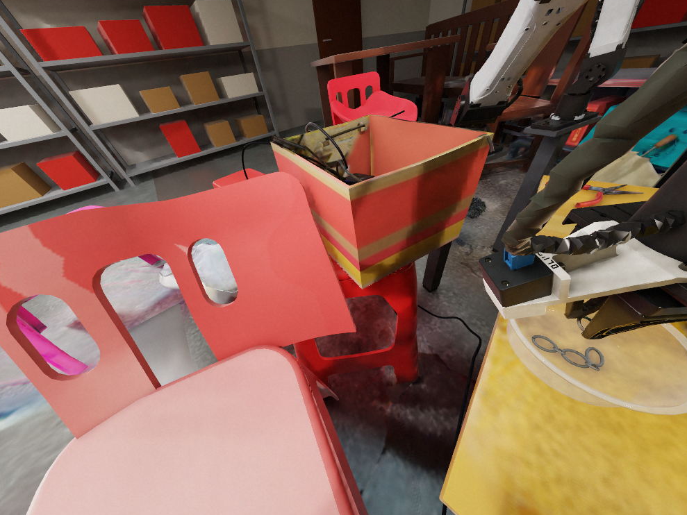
### Find out if the faded red plastic chair at 193,438 is farther than 10 centimeters from the camera
Options: Yes | No
Yes

### Find out if the red handled pliers at 587,187 is farther than 82 centimeters from the camera
Options: Yes | No
No

### Find out if the linked grey metal rings at 588,359 is farther than 9 centimeters from the camera
Options: Yes | No
Yes

### Find out if the surface at 680,156 is farther than 60 centimeters from the camera
Options: No | Yes
Yes

### Find out if the surface at 478,241 is farther than 200 centimeters from the camera
Options: Yes | No
No

